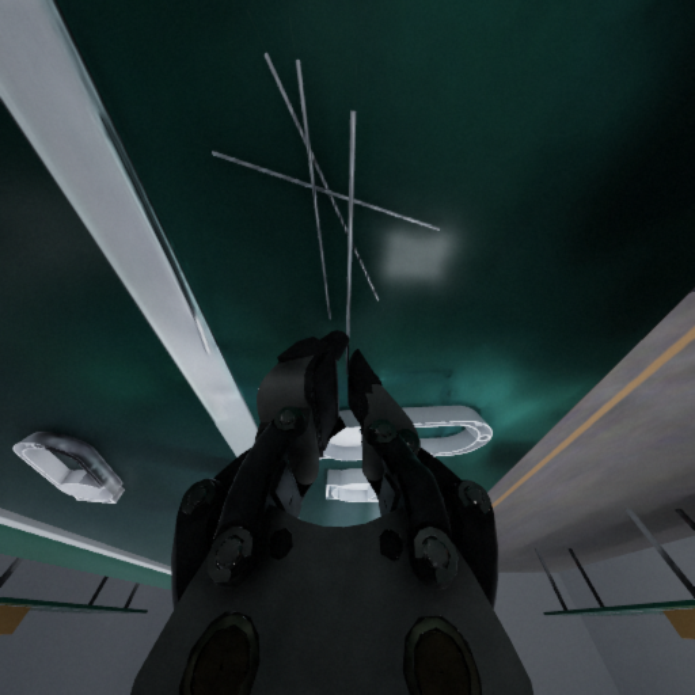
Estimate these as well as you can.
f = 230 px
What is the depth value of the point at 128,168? 9.9 centimeters
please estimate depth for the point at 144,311 14.4 centimeters
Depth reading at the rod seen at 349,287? 9.5 centimeters
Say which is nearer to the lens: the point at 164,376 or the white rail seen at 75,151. the white rail seen at 75,151
